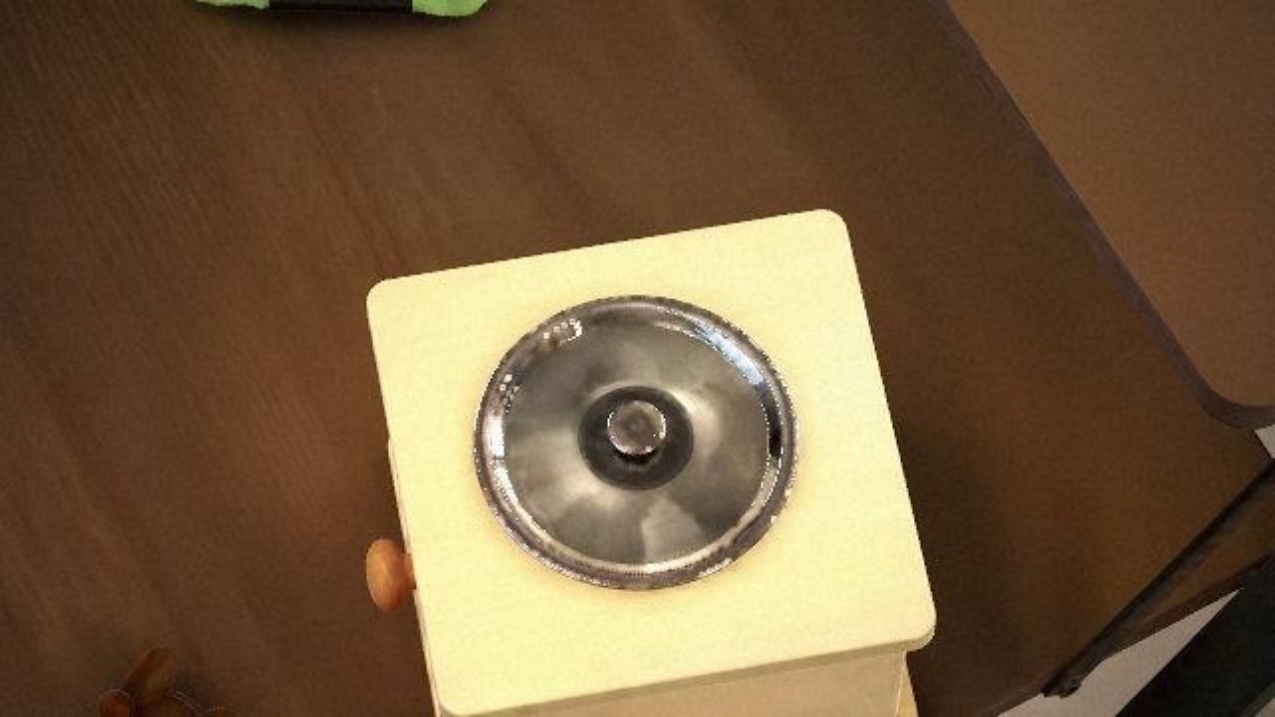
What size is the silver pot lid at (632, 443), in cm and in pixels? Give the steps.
True span ≈ 9.9 cm
Endpoints: (472, 443), (798, 443)
Span in pixels = 798 - 472 = 326 px
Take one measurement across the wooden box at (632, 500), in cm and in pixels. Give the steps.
True span ≈ 16.9 cm
Endpoints: (374, 542), (900, 457)
Span in pixels = √((900 - 374)² + (542 - 457)²) = 533 px
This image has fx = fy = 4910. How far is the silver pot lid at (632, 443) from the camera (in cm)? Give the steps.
Distance from the camera = focal length × true span / span in pixels = 4910 × 9.9 / 326 = 149.1 cm
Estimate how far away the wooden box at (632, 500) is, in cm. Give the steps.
Distance from the camera = focal length × true span / span in pixels = 4910 × 16.9 / 533 = 155.7 cm
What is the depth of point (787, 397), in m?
1.490
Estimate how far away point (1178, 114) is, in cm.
152.0
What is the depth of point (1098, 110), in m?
1.520
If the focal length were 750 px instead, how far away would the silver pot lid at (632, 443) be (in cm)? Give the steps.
Distance from the camera = focal length × true span / span in pixels = 750 × 9.9 / 326 = 22.8 cm
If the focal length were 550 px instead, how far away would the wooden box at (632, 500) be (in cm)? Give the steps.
Distance from the camera = focal length × true span / span in pixels = 550 × 16.9 / 533 = 17.4 cm
